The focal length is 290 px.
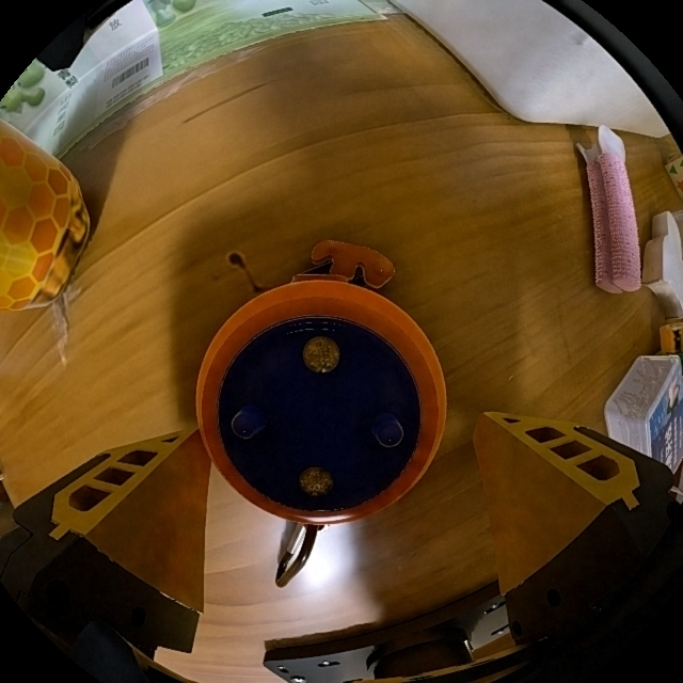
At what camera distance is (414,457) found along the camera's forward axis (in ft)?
0.24

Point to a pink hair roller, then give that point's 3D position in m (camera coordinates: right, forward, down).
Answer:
(607, 173), at (0.152, 0.093, -0.096)

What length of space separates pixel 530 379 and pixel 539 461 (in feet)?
0.24

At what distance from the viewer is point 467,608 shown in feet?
0.34

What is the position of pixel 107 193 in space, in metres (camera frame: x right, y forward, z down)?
(-0.129, 0.106, -0.082)

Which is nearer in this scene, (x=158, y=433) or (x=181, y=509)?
(x=181, y=509)

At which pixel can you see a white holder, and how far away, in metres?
(658, 266), 0.102 metres

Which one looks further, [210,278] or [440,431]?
[210,278]

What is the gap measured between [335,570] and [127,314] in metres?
0.16

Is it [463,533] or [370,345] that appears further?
[463,533]

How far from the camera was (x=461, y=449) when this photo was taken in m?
0.11

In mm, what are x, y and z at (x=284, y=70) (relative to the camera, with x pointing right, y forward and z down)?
(-32, 109, -153)

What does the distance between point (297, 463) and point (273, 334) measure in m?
0.04

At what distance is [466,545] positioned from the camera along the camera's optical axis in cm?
11.4

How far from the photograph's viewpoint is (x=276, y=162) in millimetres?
110

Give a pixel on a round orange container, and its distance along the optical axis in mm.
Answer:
(288,431), 73 mm

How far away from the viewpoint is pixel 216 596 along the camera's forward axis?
10.9cm

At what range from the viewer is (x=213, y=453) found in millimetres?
72

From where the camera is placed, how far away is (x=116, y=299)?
107mm

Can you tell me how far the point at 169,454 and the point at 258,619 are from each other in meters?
0.14
